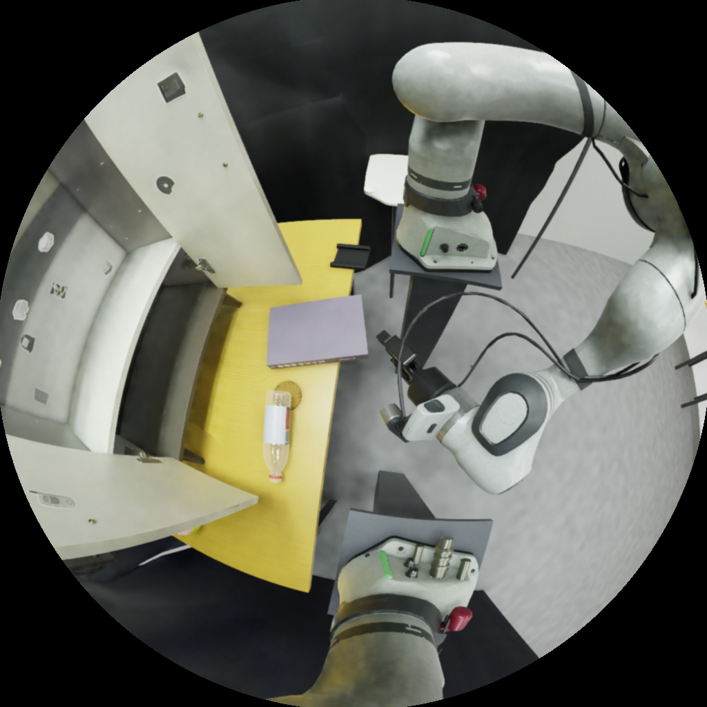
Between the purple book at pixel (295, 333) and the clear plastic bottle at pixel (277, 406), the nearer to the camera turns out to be the clear plastic bottle.
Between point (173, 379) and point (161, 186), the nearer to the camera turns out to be point (161, 186).
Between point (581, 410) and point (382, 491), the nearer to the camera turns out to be point (382, 491).
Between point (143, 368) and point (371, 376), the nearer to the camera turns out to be point (143, 368).
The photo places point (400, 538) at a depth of 29 cm.
